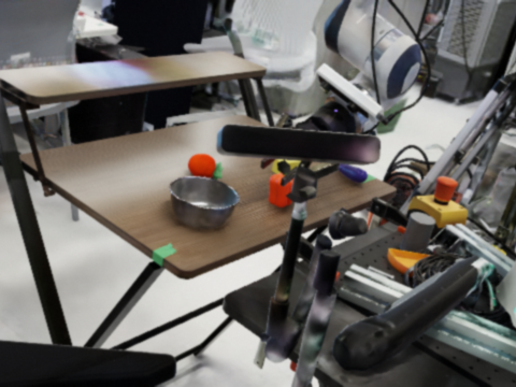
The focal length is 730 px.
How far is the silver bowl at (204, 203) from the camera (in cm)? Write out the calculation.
Actual size ≈ 11.1 cm
Edge pixels: (170, 202), (238, 202)
Apparent size = 238 − 170 = 68 px
Distance = focal length × actual size ÷ apparent size = 730 × 11.1 ÷ 68 = 119.2 cm
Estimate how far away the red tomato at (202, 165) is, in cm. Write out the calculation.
Actual size ≈ 6.8 cm
Edge pixels: (188, 163), (223, 168)
Apparent size = √((223 − 188)² + (168 − 163)²) = 35 px
Distance = focal length × actual size ÷ apparent size = 730 × 6.8 ÷ 35 = 141.8 cm
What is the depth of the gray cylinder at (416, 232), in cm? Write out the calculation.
Actual size ≈ 4.2 cm
Edge pixels: (405, 229), (429, 237)
Apparent size = √((429 − 405)² + (237 − 229)²) = 25 px
Distance = focal length × actual size ÷ apparent size = 730 × 4.2 ÷ 25 = 122.6 cm
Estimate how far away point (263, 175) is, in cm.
144.1
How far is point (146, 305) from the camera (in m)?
2.190
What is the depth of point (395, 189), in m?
1.509
